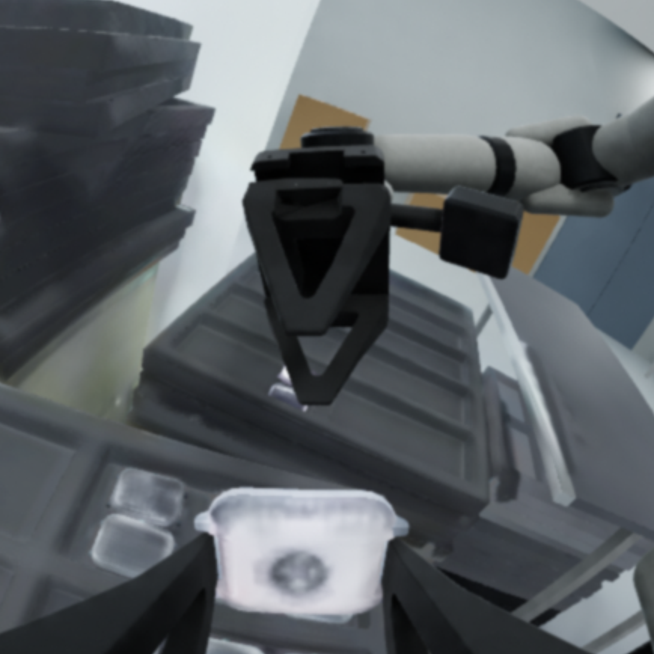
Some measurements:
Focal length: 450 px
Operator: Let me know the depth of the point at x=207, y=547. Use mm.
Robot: 90
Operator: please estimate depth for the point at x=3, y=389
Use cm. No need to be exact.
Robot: 26
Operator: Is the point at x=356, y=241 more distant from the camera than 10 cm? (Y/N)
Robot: Y
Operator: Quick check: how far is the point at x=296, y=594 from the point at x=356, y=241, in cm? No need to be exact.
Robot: 13
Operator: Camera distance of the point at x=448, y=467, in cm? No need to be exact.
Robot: 50
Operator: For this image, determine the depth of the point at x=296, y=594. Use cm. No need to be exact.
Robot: 10
